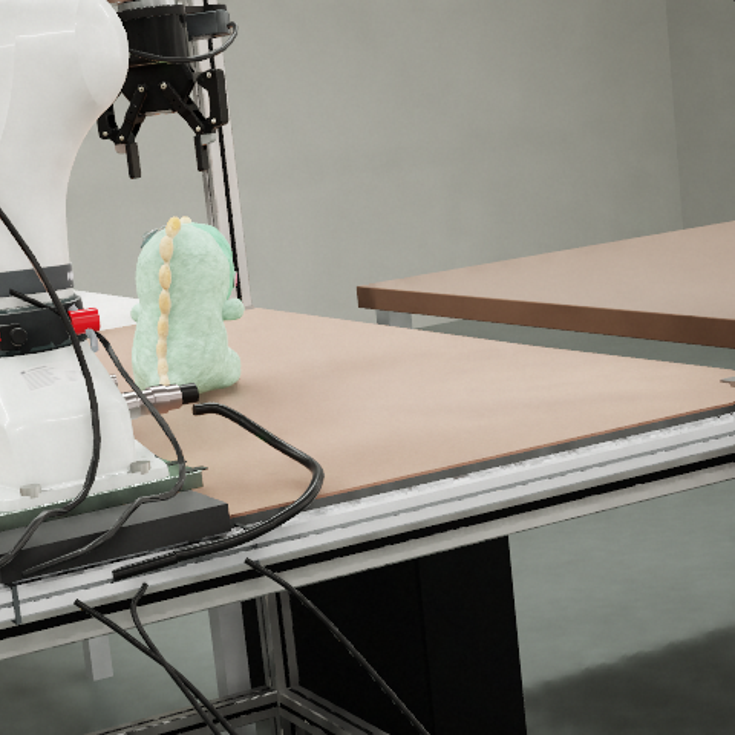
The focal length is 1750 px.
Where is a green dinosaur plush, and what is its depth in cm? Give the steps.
Pixel: (193, 268)
Edges: (139, 301), (243, 307)
Span in pixels = sqrt((243 - 139)^2 + (307 - 301)^2) = 104 px
Physical span: about 11.3 cm
Depth = focal length * physical span / span in pixels = 1750 * 11.3 / 104 = 190.1 cm
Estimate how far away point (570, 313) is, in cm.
226.0
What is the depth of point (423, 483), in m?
1.41
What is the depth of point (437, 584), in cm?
240.9
